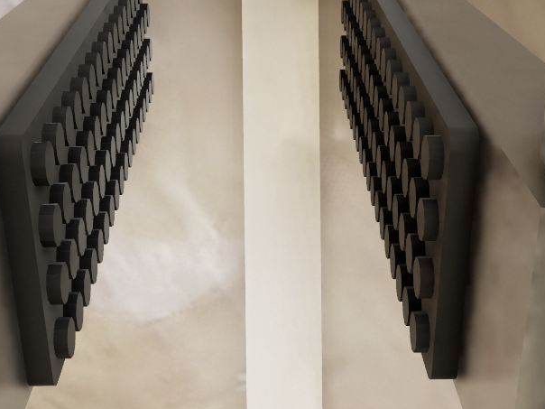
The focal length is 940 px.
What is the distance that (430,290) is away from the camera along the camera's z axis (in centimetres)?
6.9

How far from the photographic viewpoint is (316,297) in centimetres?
19.9

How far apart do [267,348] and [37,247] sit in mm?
142

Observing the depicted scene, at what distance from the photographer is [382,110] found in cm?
8.9

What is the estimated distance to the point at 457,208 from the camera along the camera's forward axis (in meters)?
0.064

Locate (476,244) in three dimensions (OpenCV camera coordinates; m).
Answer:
(0.014, 0.003, 0.064)

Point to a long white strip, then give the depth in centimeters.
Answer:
(283, 75), 18.0 centimeters

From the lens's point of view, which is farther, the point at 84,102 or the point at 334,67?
the point at 334,67

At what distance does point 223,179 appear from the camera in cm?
19.2

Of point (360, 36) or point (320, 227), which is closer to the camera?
point (360, 36)

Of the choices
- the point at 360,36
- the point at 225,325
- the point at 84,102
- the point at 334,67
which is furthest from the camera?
the point at 225,325

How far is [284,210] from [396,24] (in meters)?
0.104

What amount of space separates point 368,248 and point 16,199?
0.140 meters

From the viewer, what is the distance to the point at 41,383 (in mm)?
70

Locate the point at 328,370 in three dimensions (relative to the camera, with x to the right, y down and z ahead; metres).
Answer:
(0.013, 0.038, 0.210)

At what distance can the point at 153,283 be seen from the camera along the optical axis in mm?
201

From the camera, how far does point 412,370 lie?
21.0cm

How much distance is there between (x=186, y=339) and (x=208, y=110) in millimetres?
53
